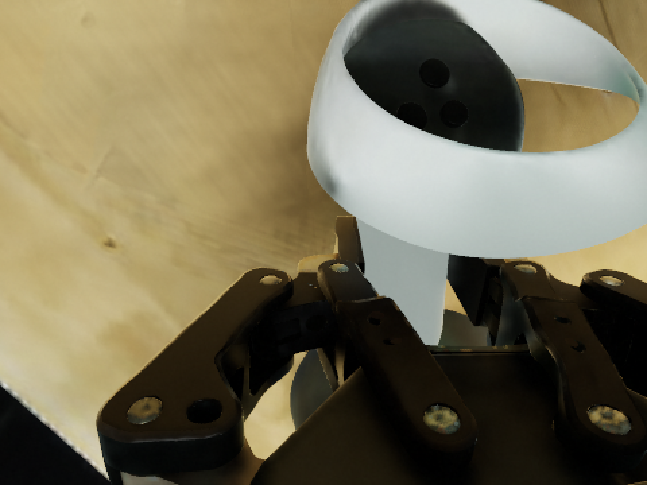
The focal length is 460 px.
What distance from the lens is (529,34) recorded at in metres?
0.140

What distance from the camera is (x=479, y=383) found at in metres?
0.087

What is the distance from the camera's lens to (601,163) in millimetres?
111

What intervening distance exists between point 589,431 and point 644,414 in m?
0.020

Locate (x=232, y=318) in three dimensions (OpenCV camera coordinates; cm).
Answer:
(-2.0, 1.7, 10.2)

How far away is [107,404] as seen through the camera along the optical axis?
77 mm

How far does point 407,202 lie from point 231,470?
0.225ft

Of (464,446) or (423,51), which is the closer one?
(464,446)

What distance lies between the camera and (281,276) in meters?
0.117

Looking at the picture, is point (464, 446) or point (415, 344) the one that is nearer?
point (464, 446)

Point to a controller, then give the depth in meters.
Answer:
(395,84), 0.130 meters

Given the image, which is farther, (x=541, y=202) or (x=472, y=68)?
(x=472, y=68)

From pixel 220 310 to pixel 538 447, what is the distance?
67 millimetres

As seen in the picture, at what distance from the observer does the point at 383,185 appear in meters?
0.112

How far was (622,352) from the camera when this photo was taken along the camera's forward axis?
0.125 meters

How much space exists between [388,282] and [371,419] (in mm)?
78

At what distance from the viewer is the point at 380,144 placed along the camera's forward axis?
10.9 centimetres

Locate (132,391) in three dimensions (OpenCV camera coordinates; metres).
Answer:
(-0.034, 0.026, 0.080)
